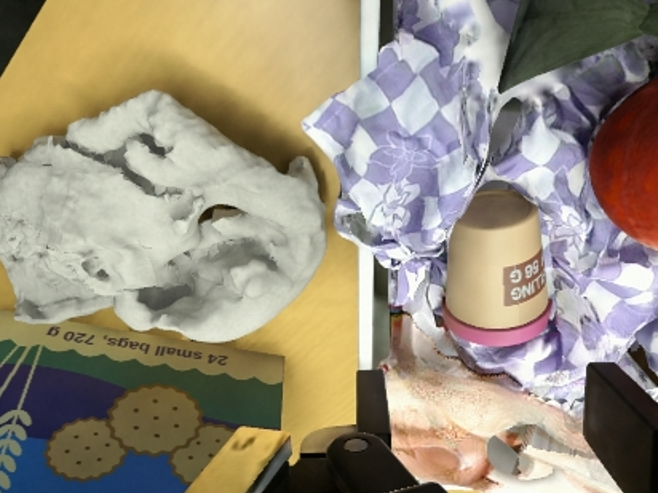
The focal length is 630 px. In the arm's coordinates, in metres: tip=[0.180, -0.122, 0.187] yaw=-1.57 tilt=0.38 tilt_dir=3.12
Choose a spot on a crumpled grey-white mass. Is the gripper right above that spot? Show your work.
Crumpled grey-white mass: at (66, 246)
Where the gripper would land: (440, 213)
Gap right in the image: about -0.207 m
Gap up in the image: about -0.072 m
Image right, in the arm's axes = (cos(yaw), sin(yaw)) = (cos(-1.57), sin(-1.57)) = (0.001, -1.000)
Image up, in the arm's axes = (-sin(yaw), cos(yaw)) = (1.000, 0.001)
Move = gap right * image right + gap up * image up = -0.207 * (0.001, -1.000) + (-0.072) * (1.000, 0.001) = (-0.072, 0.207) m
Goal = tip + move = (0.180, -0.122) + (-0.072, 0.207) = (0.108, 0.085) m
Distance to move = sqrt((-0.072)^2 + 0.207^2) = 0.219 m
Lined up (within 0.02 m)? 0.219 >= 0.02, so no
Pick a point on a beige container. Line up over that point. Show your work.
Beige container: at (510, 276)
Where the gripper would land: (440, 213)
Gap right in the image: about 0.031 m
Gap up in the image: about -0.032 m
Image right, in the arm's axes = (cos(yaw), sin(yaw)) = (cos(-1.57), sin(-1.57)) = (0.001, -1.000)
Image up, in the arm's axes = (-sin(yaw), cos(yaw)) = (1.000, 0.001)
Move = gap right * image right + gap up * image up = 0.031 * (0.001, -1.000) + (-0.032) * (1.000, 0.001) = (-0.032, -0.031) m
Goal = tip + move = (0.180, -0.122) + (-0.032, -0.031) = (0.148, -0.153) m
Distance to move = sqrt((-0.032)^2 + (-0.031)^2) = 0.045 m
Lined up before the move (within 0.02 m)? 0.045 >= 0.02, so no
